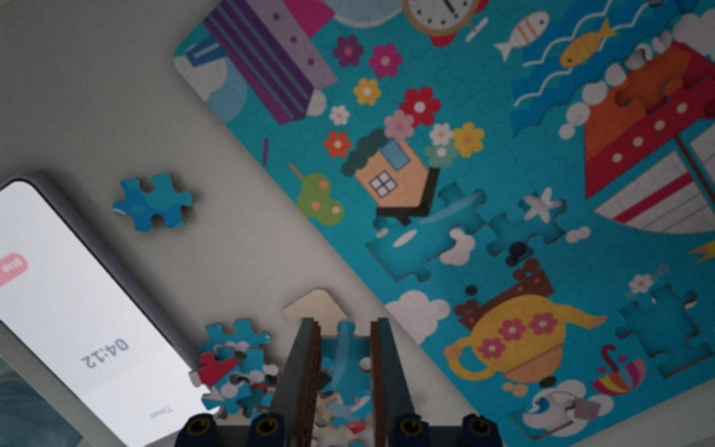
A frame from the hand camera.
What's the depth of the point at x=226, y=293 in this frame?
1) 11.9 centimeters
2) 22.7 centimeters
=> 2
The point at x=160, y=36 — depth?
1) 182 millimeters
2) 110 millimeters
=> 1
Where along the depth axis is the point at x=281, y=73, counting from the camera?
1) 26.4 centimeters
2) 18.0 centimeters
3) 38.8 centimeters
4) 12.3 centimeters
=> 2
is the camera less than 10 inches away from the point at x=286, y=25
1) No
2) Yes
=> 2
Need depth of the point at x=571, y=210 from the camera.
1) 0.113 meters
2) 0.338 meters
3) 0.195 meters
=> 3
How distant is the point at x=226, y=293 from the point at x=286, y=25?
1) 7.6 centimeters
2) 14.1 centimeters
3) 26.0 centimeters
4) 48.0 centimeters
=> 2
